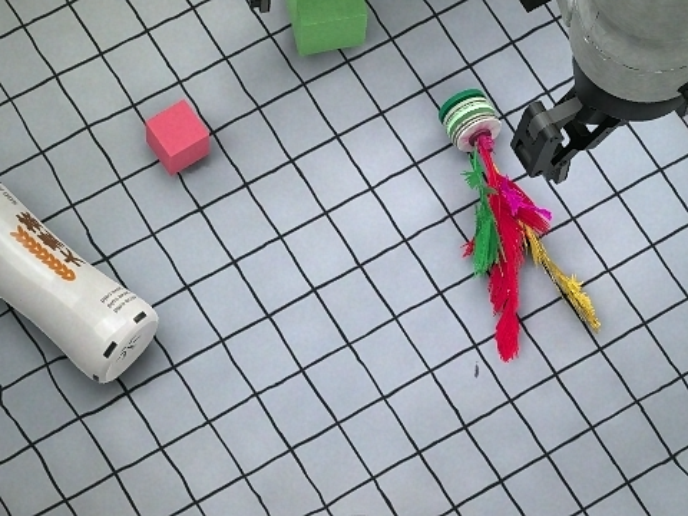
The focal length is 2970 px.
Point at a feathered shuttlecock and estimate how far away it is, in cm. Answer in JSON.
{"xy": [472, 116], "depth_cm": 215.1}
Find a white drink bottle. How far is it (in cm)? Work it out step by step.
Position in the image: (91, 317)
Edge pixels: (29, 319), (80, 257)
Span in pixels = sqrt((80 - 29)^2 + (319 - 257)^2) = 80 px
Physical span ≈ 5.6 cm
Distance from the camera = focal length * physical span / span in pixels = 2970 * 5.6 / 80 = 207.9 cm
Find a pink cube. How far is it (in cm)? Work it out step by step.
Position in the image: (179, 139)
Edge pixels: (162, 111), (193, 163)
Span in pixels = sqrt((193 - 162)^2 + (163 - 111)^2) = 61 px
Physical span ≈ 4.6 cm
Distance from the camera = focal length * physical span / span in pixels = 2970 * 4.6 / 61 = 224.0 cm
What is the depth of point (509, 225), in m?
2.138
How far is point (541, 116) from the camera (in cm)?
176.2
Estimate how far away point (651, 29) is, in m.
1.609
